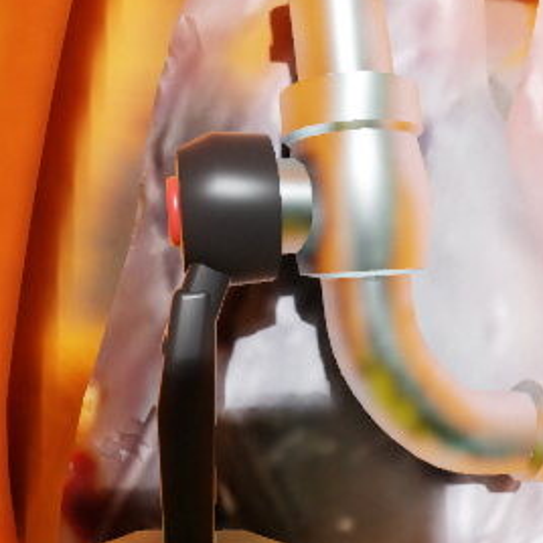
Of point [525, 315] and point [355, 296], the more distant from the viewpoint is point [525, 315].
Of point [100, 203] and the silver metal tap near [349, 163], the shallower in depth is the silver metal tap near [349, 163].
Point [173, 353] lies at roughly 7.4 cm from the camera.
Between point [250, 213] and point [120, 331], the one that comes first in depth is point [250, 213].
